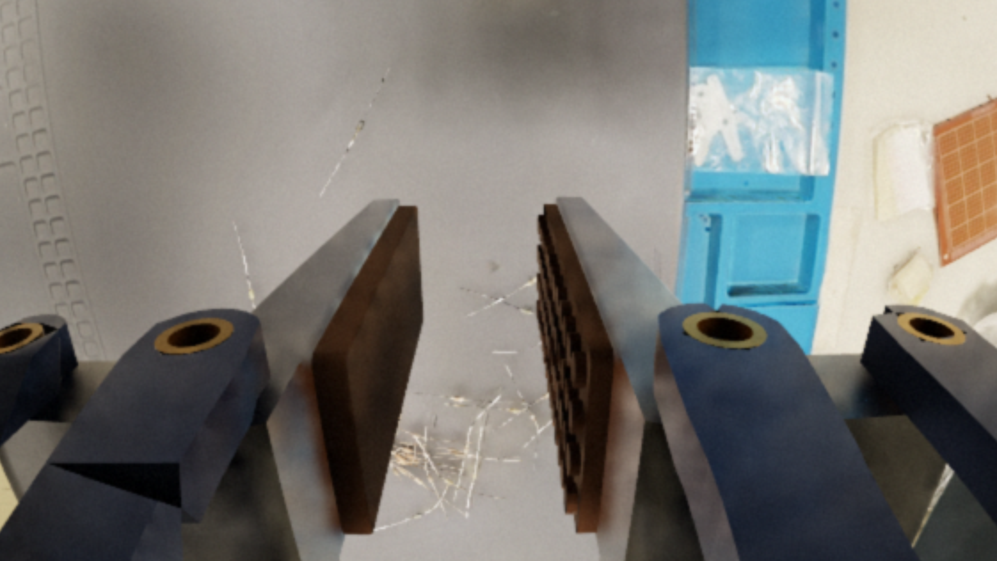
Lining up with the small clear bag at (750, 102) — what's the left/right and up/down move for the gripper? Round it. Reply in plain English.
You'd go 10 centimeters to the right and 2 centimeters up.
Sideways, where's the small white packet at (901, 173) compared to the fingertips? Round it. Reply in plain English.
Should be 18 centimeters to the right.
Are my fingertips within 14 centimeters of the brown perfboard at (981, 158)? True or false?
false
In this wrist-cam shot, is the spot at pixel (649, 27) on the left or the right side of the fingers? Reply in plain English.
Right, no doubt.
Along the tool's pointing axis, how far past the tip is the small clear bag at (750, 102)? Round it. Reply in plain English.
It's 13 centimeters.
